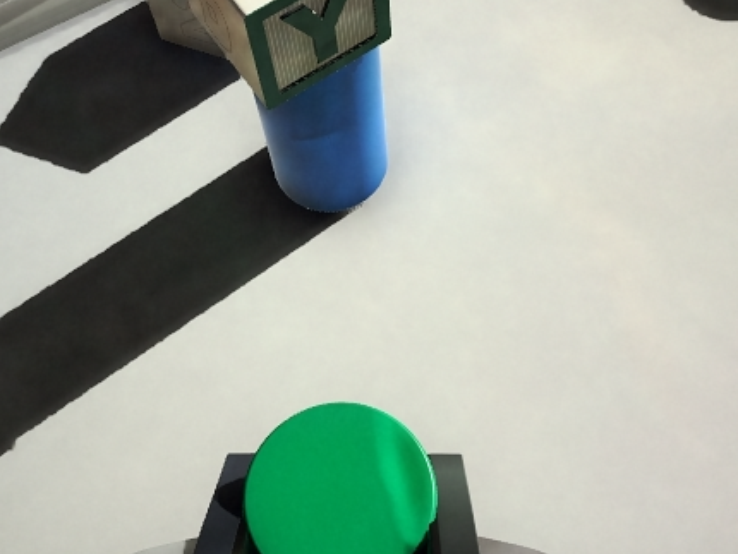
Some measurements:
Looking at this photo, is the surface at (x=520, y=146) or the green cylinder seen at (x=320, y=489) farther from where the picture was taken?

The surface at (x=520, y=146).

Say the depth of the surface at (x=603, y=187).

26.9 cm.

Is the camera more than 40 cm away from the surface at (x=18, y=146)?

No.

